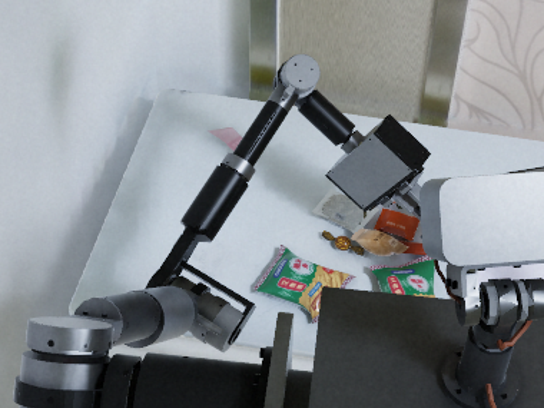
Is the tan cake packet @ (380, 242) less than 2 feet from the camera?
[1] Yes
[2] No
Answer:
[2] No
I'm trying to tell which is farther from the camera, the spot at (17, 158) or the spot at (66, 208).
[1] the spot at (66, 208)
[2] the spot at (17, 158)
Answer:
[1] the spot at (66, 208)
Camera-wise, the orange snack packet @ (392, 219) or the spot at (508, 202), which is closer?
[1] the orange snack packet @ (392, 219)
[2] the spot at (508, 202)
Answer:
[2] the spot at (508, 202)
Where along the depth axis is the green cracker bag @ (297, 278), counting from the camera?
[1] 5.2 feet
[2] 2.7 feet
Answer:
[1] 5.2 feet
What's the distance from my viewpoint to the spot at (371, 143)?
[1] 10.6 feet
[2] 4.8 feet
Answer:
[2] 4.8 feet
